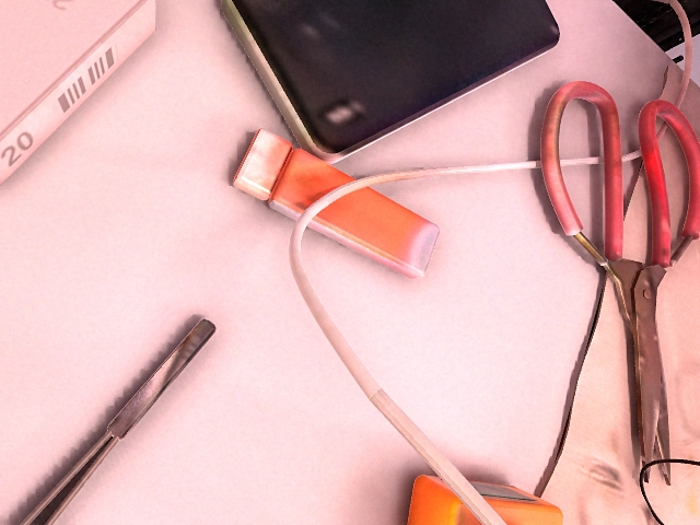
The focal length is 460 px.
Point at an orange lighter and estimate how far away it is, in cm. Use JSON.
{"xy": [360, 216], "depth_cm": 18.2}
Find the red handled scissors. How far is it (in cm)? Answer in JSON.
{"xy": [653, 398], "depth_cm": 23.4}
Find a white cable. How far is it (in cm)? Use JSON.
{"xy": [307, 291], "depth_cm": 12.1}
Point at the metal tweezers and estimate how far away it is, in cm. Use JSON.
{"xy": [176, 365], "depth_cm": 15.2}
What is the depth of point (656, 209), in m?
0.254
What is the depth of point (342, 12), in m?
0.191
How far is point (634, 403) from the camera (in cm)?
23.7
